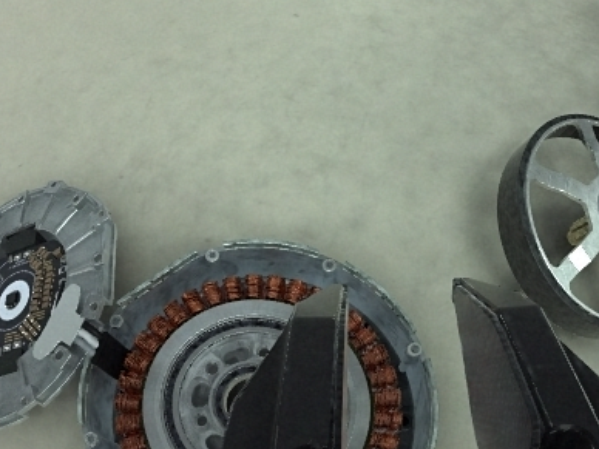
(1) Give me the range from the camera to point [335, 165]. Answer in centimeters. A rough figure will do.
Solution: Somewhere near 20 cm.
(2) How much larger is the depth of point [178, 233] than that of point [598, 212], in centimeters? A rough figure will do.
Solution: 3 cm behind.
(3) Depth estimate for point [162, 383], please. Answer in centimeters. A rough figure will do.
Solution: 13 cm.
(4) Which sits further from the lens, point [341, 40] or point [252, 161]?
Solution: That's point [341, 40].
